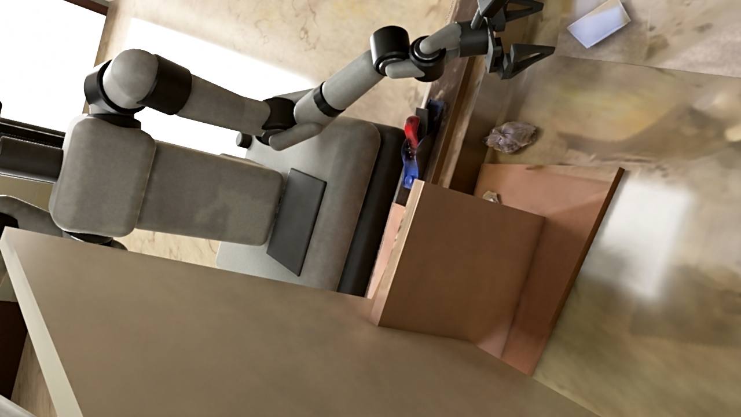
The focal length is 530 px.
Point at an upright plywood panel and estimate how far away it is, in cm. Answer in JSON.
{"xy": [486, 287], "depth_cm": 81.0}
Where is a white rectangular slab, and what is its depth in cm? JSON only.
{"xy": [607, 13], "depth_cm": 83.3}
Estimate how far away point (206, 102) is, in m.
0.910
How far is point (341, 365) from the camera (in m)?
0.484
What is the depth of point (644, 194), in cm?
76.4
